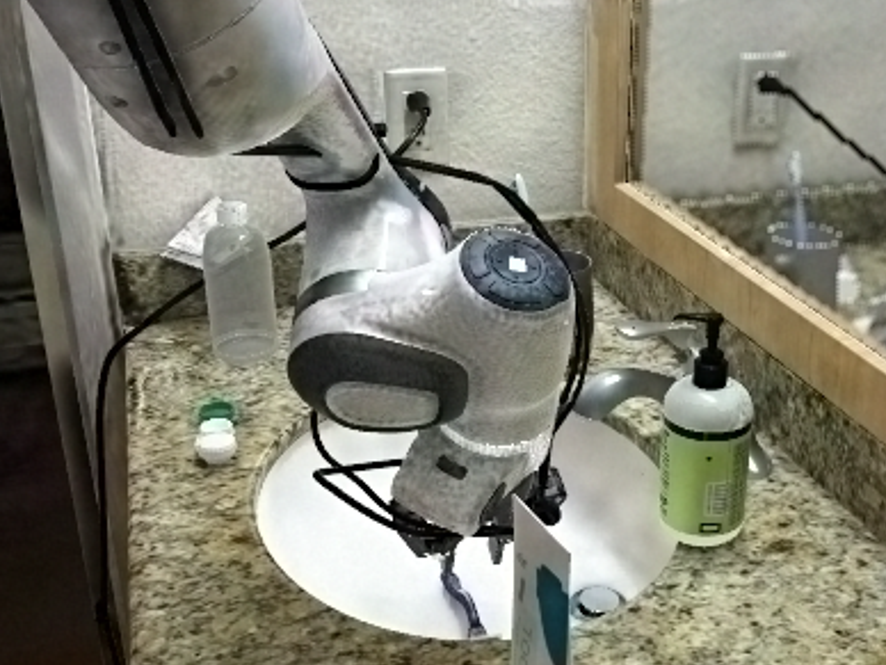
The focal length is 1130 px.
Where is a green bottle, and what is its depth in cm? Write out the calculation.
Location: (722, 421)
Endpoints: (660, 458), (748, 463)
Size in pixels = √((748 - 660)² + (463 - 458)²) = 88 px
Real size ≈ 6.6 cm
Depth = focal length · real size / size in pixels = 1130 · 6.6 / 88 = 84.8 cm
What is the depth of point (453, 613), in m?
1.03
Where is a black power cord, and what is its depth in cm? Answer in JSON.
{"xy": [103, 615], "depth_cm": 128.5}
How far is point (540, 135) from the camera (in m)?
1.35
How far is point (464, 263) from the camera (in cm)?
67.5
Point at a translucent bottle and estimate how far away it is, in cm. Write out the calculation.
Location: (236, 257)
Endpoints: (232, 224), (246, 362)
Size in pixels = √((246 - 232)² + (362 - 224)²) = 139 px
Real size ≈ 14.3 cm
Depth = focal length · real size / size in pixels = 1130 · 14.3 / 139 = 116.3 cm
